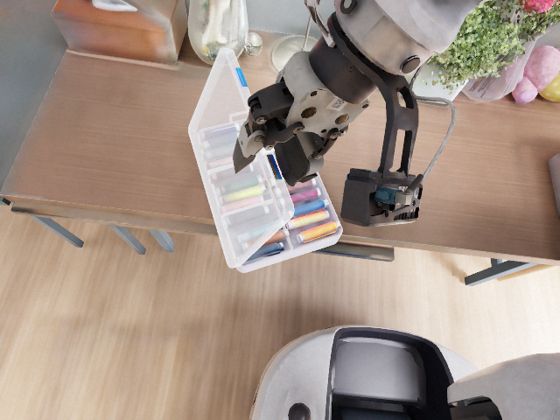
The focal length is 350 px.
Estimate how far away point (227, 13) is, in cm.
52.2
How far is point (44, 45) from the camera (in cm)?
64.2
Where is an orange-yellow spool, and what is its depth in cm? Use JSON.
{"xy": [317, 233], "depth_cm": 48.4}
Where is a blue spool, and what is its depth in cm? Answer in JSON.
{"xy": [311, 209], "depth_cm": 49.8}
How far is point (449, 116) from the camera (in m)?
0.638
